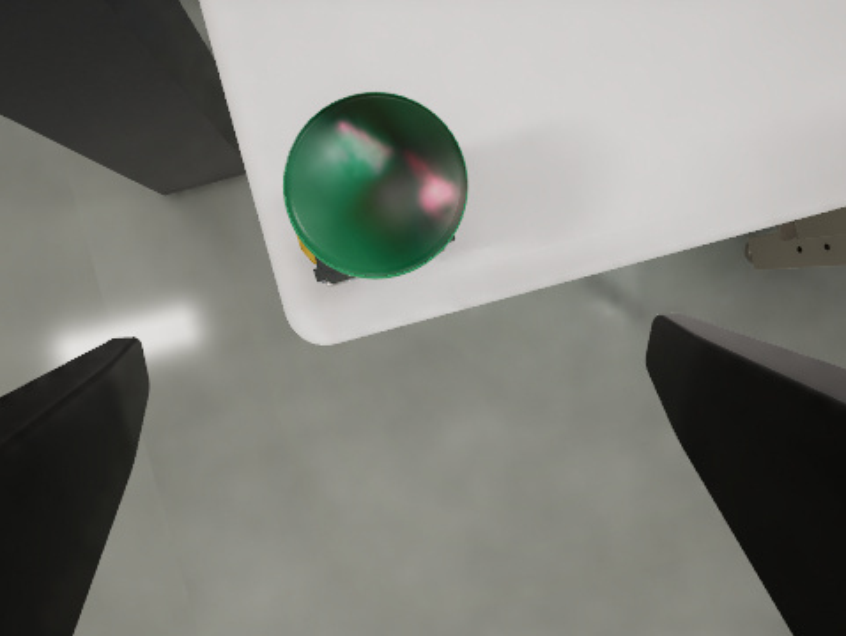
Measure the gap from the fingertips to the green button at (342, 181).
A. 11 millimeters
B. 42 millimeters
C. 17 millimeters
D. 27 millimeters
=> B
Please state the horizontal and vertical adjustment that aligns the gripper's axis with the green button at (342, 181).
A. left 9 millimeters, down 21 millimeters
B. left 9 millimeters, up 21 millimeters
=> B
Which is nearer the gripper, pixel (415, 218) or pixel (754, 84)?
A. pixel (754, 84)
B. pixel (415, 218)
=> B
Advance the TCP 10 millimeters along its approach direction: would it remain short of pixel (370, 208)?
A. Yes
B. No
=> A
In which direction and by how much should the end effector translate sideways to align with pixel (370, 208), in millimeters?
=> left 3 millimeters
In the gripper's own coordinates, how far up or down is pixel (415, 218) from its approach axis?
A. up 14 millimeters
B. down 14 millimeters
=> A
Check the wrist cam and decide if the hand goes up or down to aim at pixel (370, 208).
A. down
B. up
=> B
